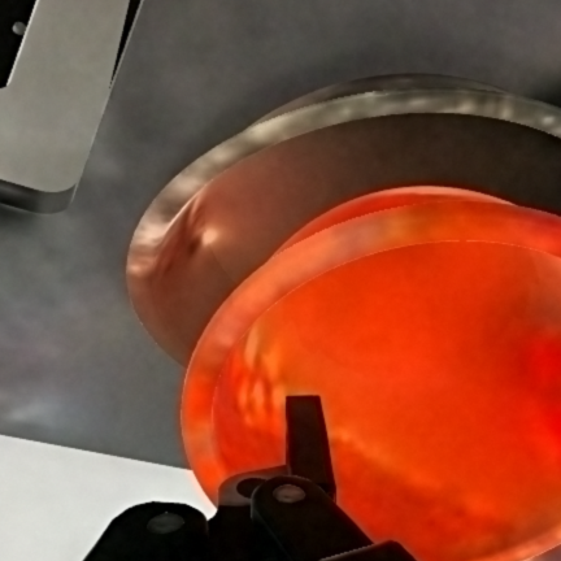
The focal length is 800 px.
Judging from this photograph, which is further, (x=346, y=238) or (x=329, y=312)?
(x=329, y=312)

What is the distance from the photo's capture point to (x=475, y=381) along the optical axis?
22.4cm

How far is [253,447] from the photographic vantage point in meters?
0.20

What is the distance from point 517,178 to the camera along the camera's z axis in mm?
190

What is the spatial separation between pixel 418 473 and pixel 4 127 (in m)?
0.15

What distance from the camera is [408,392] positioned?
0.23 meters

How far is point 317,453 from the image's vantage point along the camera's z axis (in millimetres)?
139

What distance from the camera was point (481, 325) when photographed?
0.22 metres

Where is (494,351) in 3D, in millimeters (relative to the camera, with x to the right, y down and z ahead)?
(59, 19, 221)

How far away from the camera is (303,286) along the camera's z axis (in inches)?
8.28

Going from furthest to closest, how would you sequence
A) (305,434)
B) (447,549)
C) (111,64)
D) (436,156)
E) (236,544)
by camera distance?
(111,64) > (447,549) > (436,156) > (305,434) > (236,544)

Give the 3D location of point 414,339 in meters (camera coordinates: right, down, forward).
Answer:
(0.038, 0.016, 0.223)

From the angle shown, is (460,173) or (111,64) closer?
(460,173)

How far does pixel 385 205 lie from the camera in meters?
0.16

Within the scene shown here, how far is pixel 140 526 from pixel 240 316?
0.174 ft

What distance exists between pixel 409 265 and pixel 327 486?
0.09 meters

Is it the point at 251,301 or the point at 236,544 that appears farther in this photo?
the point at 251,301

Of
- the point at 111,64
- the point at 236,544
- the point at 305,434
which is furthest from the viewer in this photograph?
the point at 111,64

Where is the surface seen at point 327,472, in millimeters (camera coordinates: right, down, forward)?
(8, 31, 133)

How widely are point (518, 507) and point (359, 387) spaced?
0.172 ft

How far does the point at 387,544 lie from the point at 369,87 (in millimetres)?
89

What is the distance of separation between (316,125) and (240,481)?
6.4 cm

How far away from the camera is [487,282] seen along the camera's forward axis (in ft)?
0.69
